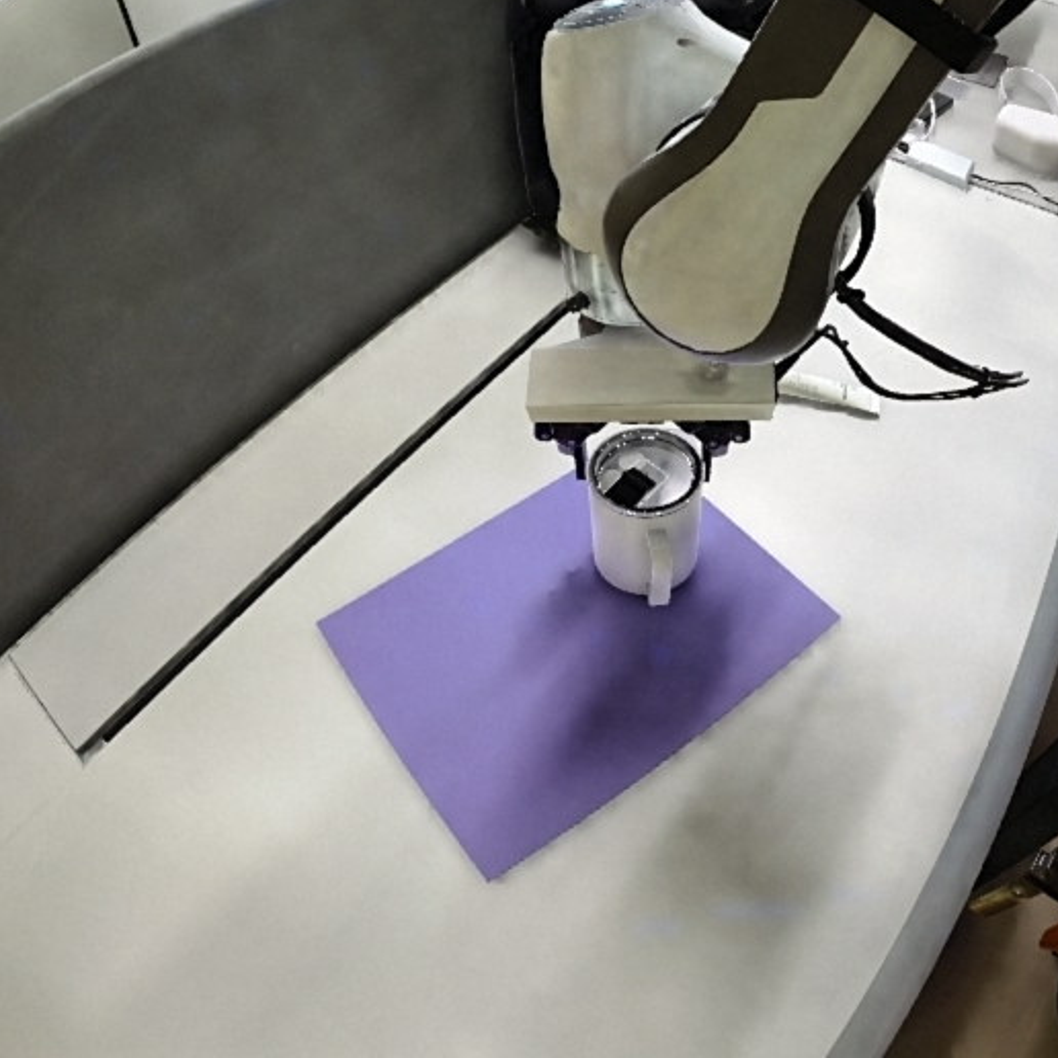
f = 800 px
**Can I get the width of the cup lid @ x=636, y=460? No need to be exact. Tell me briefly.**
Just about 9 centimeters.

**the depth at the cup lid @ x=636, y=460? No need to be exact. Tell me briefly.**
The depth is 58 centimeters.

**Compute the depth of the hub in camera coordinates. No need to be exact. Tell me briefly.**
Maybe 100 centimeters.

